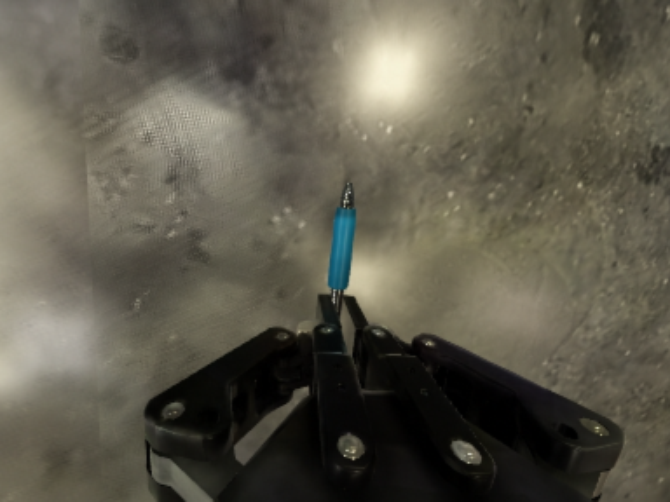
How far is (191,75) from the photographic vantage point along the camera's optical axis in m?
0.14

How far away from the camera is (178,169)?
152 millimetres

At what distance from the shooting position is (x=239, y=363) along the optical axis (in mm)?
95

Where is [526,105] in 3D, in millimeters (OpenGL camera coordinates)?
(98, 77, -177)

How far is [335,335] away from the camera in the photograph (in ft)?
0.39

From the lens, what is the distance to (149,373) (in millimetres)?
177

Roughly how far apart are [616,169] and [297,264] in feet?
0.61

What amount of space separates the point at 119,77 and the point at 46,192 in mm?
73

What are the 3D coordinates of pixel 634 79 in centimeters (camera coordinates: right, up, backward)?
(15.3, 9.0, -18.4)

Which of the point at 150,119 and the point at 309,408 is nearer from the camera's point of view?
the point at 309,408

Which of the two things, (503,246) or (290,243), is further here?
(503,246)

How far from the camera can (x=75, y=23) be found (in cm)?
12.8

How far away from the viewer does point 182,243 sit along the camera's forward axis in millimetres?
161

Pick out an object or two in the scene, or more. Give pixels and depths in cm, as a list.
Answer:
- blue pen (341,230): 15.2 cm

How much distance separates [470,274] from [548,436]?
0.12 meters

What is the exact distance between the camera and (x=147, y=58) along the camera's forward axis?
0.450ft

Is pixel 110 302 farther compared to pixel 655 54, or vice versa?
pixel 655 54

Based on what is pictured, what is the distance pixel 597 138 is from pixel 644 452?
234mm
